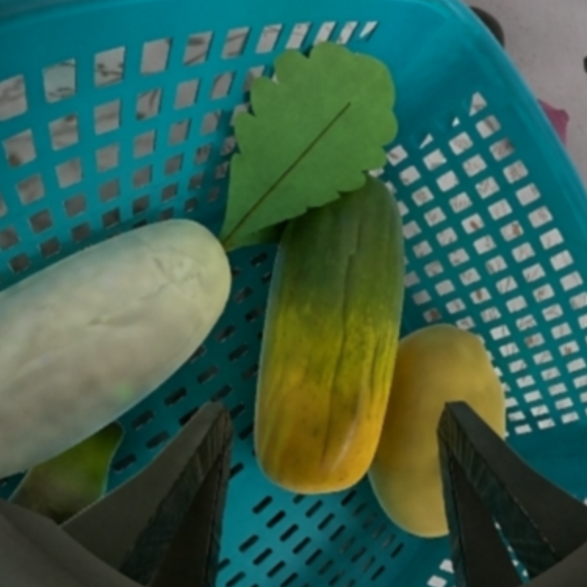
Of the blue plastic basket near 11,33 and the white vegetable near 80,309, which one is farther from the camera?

The white vegetable

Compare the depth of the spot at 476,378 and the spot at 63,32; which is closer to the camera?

The spot at 63,32

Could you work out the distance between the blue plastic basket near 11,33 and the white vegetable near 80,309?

60 millimetres

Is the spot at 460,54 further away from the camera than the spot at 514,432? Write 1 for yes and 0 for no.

0

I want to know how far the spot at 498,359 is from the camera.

171 millimetres

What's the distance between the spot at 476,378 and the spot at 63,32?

161 millimetres

